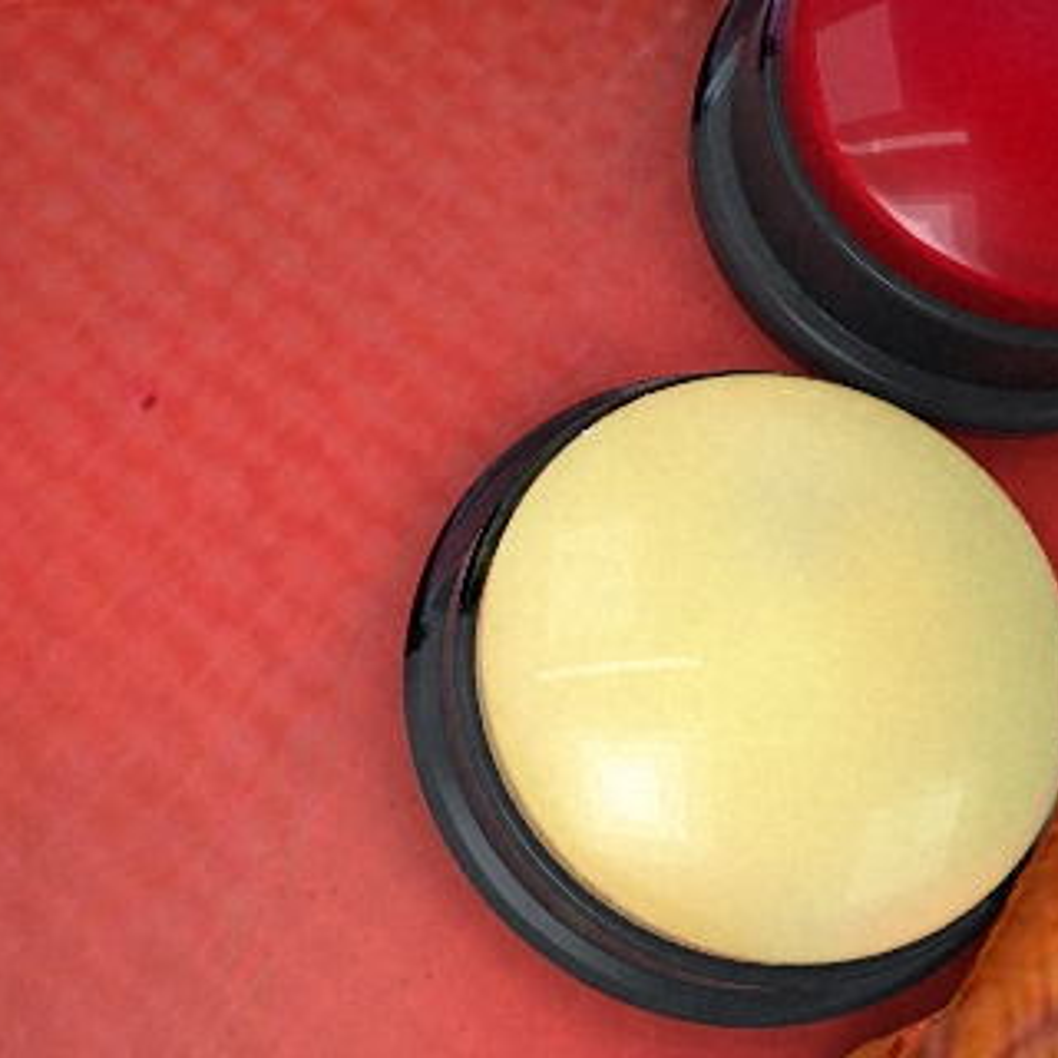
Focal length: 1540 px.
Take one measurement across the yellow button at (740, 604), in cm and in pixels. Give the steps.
Physical size: about 8.2 cm
Opposite edges: (740, 370), (740, 1028)
Size in the image = 1028 - 370 = 658 px
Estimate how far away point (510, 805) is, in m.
0.185
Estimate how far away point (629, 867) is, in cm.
17.4
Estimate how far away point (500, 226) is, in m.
0.232
